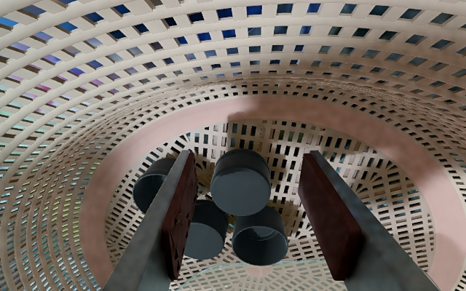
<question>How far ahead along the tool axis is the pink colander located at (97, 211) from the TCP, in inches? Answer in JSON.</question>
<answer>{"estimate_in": 1.4}</answer>
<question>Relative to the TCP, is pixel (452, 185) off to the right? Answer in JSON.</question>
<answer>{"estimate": true}</answer>
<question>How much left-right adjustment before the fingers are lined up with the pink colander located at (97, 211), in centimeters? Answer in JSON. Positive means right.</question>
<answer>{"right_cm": -10.2}</answer>
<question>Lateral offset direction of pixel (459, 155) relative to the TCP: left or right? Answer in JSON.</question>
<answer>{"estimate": "right"}</answer>
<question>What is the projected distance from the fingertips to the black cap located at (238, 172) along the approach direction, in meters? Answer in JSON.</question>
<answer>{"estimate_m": 0.009}</answer>
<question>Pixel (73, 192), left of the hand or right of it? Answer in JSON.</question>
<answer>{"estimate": "left"}</answer>
